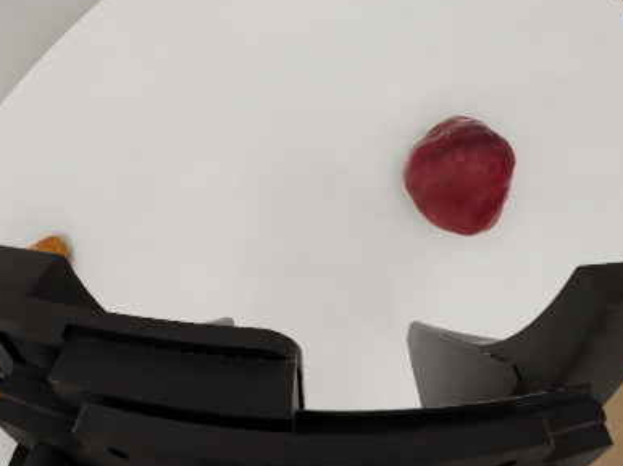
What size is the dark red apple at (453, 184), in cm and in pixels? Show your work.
Actual size ≈ 7.2 cm
Edge pixels: (433, 225), (484, 124)
Size in the image = sqrt((484 - 433)^2 + (225 - 124)^2) = 113 px
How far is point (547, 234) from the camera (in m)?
0.266
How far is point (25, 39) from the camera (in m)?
0.450
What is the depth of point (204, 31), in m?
0.381
